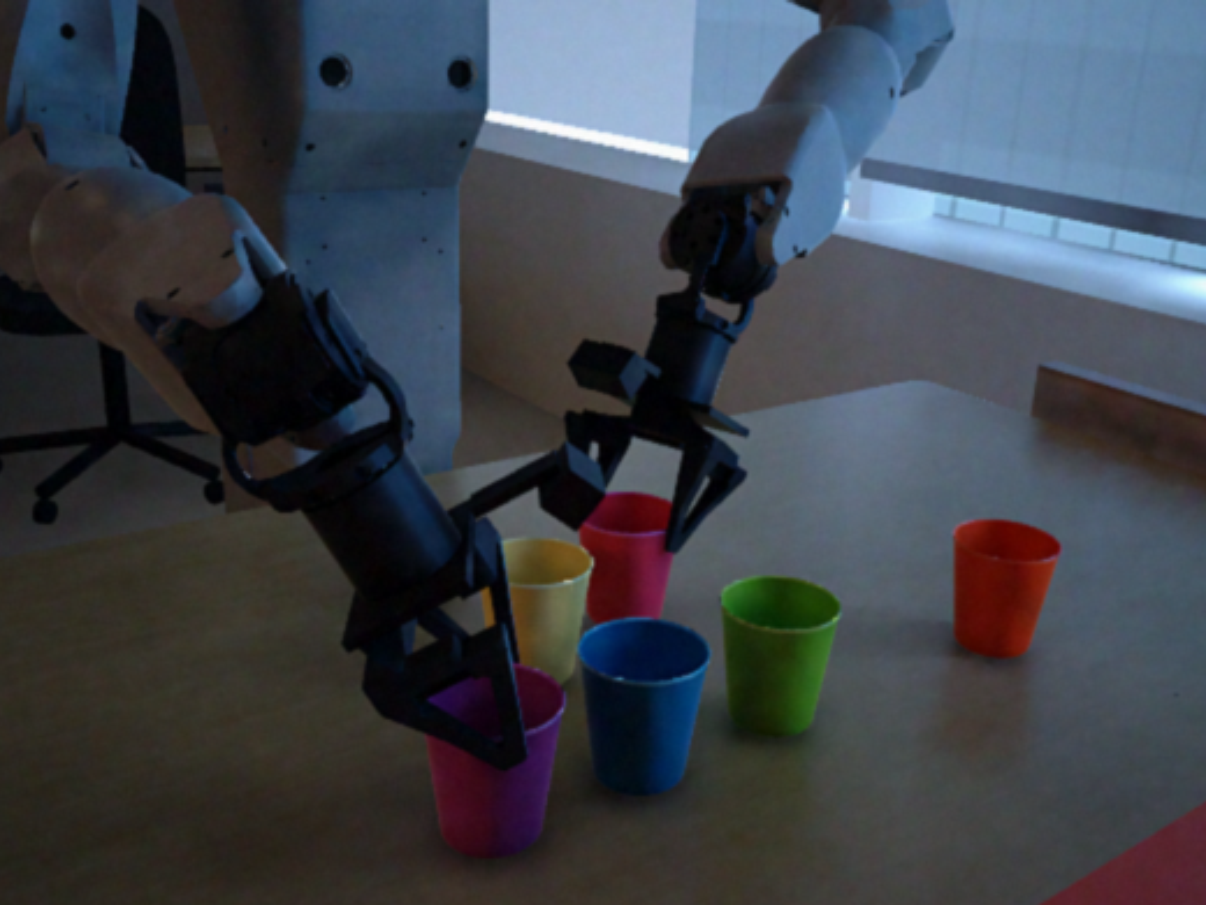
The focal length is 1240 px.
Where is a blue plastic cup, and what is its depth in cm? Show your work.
Pixel: (634, 741)
Opposite edges: (643, 617), (643, 795)
Size in pixels = 795 - 617 = 178 px
True size ~ 10.3 cm
Distance = focal length * true size / size in pixels = 1240 * 10.3 / 178 = 71.8 cm
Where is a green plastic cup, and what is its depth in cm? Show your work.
Pixel: (773, 685)
Opposite edges: (780, 575), (780, 737)
Size in pixels = 737 - 575 = 162 px
True size ~ 10.3 cm
Distance = focal length * true size / size in pixels = 1240 * 10.3 / 162 = 78.8 cm
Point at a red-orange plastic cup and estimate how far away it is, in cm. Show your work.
Pixel: (991, 551)
Opposite edges: (1007, 519), (1007, 658)
Size in pixels = 658 - 519 = 139 px
True size ~ 10.3 cm
Distance = focal length * true size / size in pixels = 1240 * 10.3 / 139 = 91.9 cm
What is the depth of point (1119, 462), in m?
1.31
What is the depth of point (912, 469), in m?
1.25
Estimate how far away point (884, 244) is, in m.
2.60
